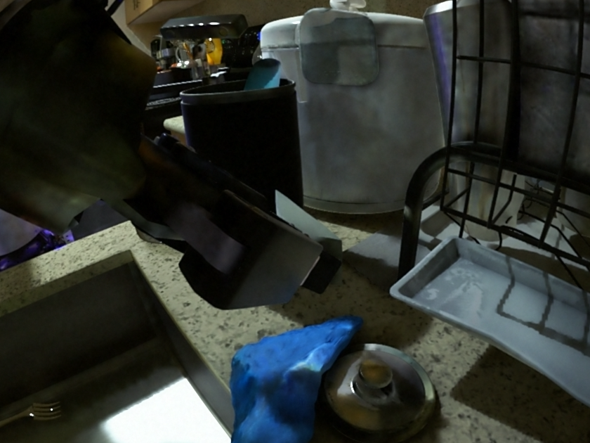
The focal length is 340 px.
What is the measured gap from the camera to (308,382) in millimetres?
186

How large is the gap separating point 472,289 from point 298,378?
12.3 centimetres

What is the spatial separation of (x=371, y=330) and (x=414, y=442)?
0.103 metres

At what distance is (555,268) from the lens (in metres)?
0.244

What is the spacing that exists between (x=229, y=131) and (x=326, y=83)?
5.74 inches

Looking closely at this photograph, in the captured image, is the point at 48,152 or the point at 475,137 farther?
the point at 475,137

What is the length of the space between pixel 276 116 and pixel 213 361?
193 millimetres

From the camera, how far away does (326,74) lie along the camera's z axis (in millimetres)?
334

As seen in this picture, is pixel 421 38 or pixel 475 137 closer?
pixel 475 137

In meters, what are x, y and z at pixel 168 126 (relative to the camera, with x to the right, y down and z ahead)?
(-0.450, -0.332, 1.129)

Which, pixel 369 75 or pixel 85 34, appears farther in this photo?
pixel 369 75

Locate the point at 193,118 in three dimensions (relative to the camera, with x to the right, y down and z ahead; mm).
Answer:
(-80, -80, 253)

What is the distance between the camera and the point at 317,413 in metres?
0.198

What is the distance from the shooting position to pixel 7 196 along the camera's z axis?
0.078 metres

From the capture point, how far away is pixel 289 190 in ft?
0.959

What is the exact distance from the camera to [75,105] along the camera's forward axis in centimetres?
7.4

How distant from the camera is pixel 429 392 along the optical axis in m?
0.193

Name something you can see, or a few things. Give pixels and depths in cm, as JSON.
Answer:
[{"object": "dish rack", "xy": [539, 244], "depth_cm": 13.6}, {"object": "blue cloth", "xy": [265, 375], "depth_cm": 20.0}, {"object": "metal sink stopper", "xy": [382, 412], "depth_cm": 18.4}, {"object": "light grey tray", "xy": [585, 356], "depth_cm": 13.3}]
